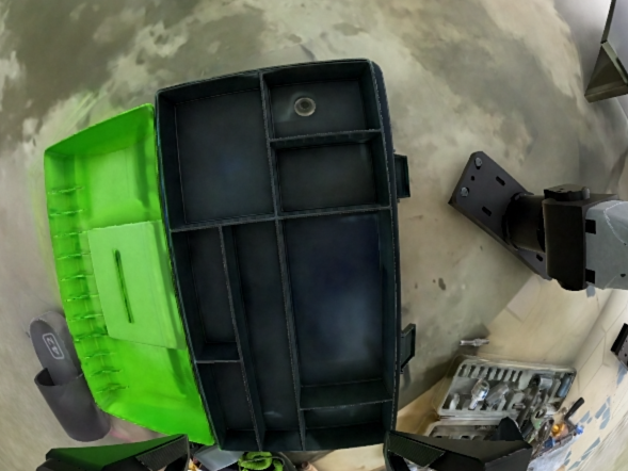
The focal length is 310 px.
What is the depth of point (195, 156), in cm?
27.1
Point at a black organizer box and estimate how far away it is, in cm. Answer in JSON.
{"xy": [153, 358], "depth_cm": 36.4}
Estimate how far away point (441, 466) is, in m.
0.074
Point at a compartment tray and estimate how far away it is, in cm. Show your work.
Pixel: (285, 337)
Edge pixels: (174, 273), (394, 249)
Span in pixels = √((394 - 174)² + (273 - 249)²) = 221 px
Physical span ≈ 19.1 cm
Distance from the camera = focal length · physical span / span in pixels = 310 · 19.1 / 221 = 26.8 cm
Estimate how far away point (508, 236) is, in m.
0.282
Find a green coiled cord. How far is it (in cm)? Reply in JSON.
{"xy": [248, 461], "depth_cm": 37.8}
